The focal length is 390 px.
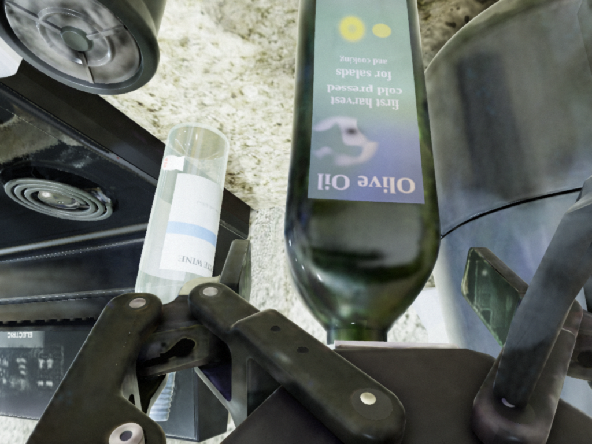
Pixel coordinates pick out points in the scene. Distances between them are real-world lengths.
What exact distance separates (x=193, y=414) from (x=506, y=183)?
1.451 feet

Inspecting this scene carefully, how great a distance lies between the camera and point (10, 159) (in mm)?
450

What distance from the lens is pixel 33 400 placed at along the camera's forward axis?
0.63 m

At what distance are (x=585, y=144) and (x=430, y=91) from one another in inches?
5.28

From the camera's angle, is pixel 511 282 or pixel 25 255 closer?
pixel 511 282

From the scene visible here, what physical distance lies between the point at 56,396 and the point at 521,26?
309 mm

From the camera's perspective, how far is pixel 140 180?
46.4 cm

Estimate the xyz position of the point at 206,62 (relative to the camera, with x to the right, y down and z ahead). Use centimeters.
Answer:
(-8.3, -14.8, 36.4)

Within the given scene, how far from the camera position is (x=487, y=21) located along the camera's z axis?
0.906 feet

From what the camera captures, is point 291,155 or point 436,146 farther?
point 436,146

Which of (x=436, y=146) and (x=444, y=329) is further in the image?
(x=444, y=329)

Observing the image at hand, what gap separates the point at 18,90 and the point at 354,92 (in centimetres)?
30.9

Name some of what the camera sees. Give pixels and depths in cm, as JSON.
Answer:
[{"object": "clear bottle", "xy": [182, 171], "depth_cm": 41.8}, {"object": "dark green bottle", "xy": [370, 115], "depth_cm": 20.0}]

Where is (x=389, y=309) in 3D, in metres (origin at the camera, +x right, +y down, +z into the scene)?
(0.042, 0.040, 0.177)

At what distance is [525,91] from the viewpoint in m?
0.24

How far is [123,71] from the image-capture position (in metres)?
0.14

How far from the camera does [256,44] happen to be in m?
0.34

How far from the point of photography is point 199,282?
0.12m
